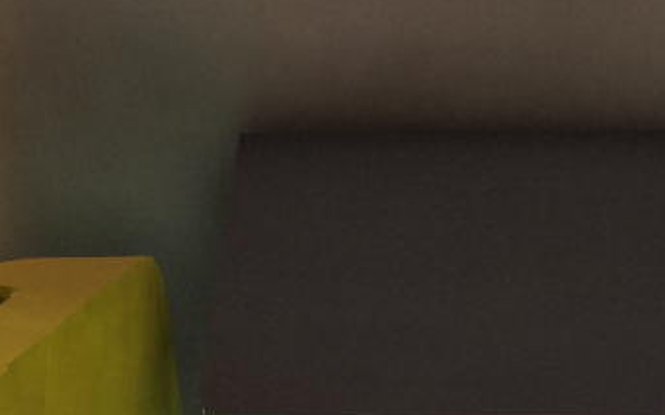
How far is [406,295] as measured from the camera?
0.246 feet

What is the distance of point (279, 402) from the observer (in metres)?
0.072

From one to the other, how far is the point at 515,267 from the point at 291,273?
0.034 feet

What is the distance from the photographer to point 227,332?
75 mm

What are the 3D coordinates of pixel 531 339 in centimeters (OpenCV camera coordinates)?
(0.9, 0.6, 7.3)

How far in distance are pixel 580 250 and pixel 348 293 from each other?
0.011m

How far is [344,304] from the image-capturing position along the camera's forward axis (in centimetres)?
7.5

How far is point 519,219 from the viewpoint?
3.03 inches

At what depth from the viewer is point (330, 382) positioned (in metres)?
0.072

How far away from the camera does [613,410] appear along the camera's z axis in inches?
2.75

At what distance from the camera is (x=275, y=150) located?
81mm

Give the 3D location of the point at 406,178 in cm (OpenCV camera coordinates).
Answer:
(0.4, -0.1, 7.9)

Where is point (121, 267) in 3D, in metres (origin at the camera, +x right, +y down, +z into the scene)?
(-0.009, 0.003, 0.073)

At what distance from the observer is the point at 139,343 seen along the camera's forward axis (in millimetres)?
75
